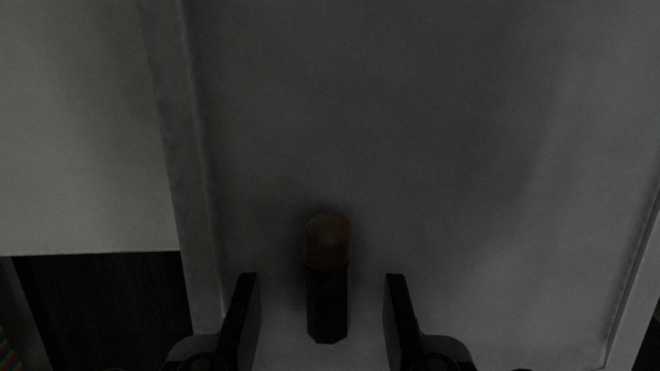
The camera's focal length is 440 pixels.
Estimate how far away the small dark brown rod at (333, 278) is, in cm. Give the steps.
Physical size: about 1.5 cm
Edge pixels: (305, 278), (350, 278)
Size in the image = 350 - 305 = 45 px
Distance = focal length * physical size / size in the image = 440 * 1.5 / 45 = 14.7 cm
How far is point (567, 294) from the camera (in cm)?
16.6
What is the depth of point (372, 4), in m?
0.123
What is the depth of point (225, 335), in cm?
11.8
